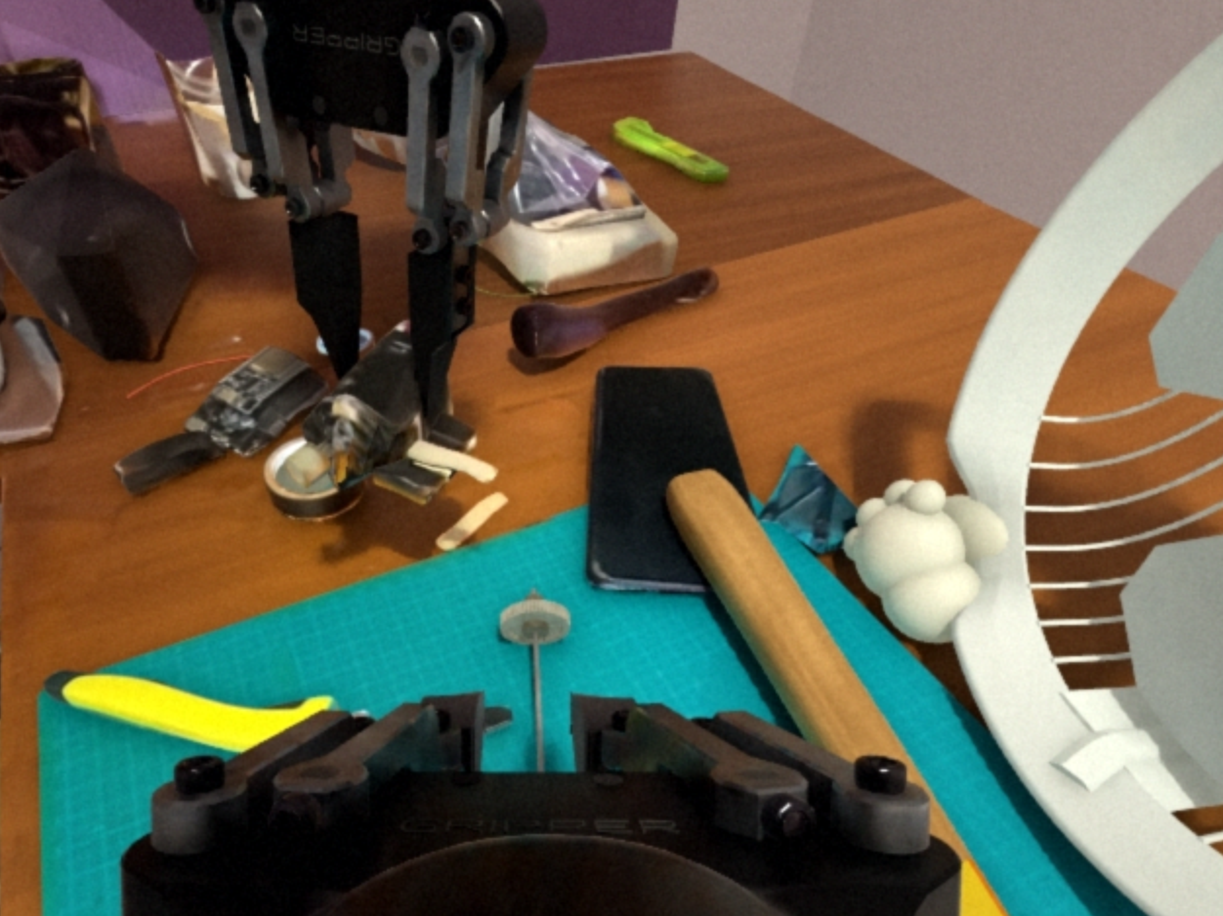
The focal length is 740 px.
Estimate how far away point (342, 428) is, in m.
0.24
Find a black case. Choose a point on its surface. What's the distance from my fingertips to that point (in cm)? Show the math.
Where the fingertips would meet: pixel (526, 703), depth: about 20.0 cm
Black case: pixel (102, 225), depth: about 40.0 cm
Forward = object depth - fingertip depth = 40.0 - 20.0 = 20.0 cm
Right of the fingertips: about -22.5 cm
Down from the fingertips: about -21.9 cm
Distance = sqrt(forward^2 + right^2 + down^2) = sqrt(20.0^2 + (-22.5)^2 + (-21.9)^2) = 37.2 cm
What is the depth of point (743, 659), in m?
0.28
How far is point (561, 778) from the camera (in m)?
0.11
